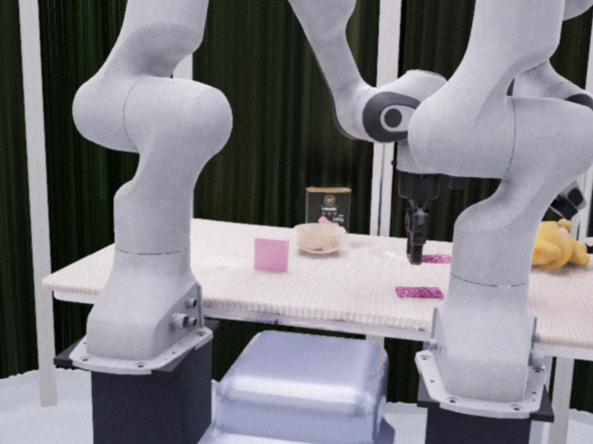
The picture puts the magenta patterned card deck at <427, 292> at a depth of 4 feet.
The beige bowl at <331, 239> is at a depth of 5 feet.
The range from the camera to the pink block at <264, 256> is 5 feet.
